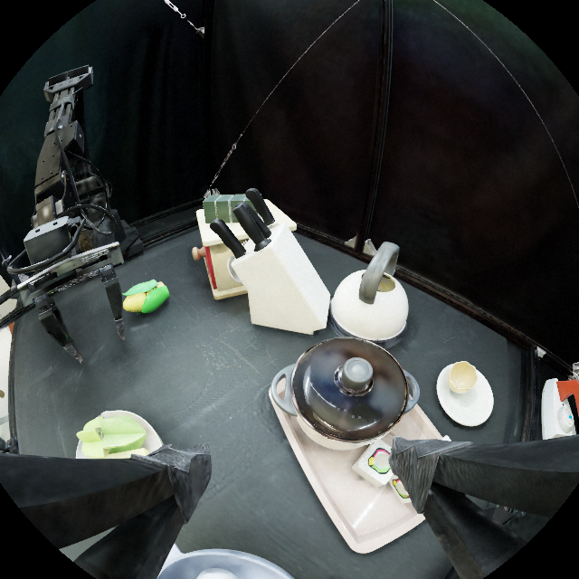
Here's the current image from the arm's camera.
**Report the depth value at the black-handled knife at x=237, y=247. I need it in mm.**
approximately 276 mm

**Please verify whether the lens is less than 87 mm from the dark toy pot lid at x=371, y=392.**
nope

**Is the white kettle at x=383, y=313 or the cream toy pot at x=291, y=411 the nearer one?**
the cream toy pot

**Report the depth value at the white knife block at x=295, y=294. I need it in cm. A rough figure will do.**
approximately 29 cm

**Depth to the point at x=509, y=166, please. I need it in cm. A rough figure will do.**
approximately 23 cm

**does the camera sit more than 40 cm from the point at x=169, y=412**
nope

